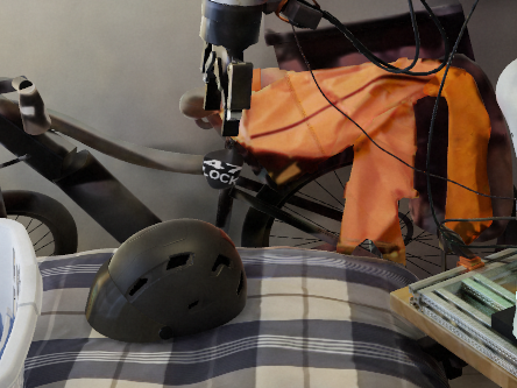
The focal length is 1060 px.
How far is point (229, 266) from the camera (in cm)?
184.8
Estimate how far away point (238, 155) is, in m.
2.473
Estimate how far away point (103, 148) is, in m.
2.566
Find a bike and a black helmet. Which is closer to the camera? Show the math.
Bike: at (34, 132), depth ≈ 219.7 cm
Black helmet: at (146, 275), depth ≈ 181.4 cm
Comparison: 181.4 < 219.7
Answer: black helmet
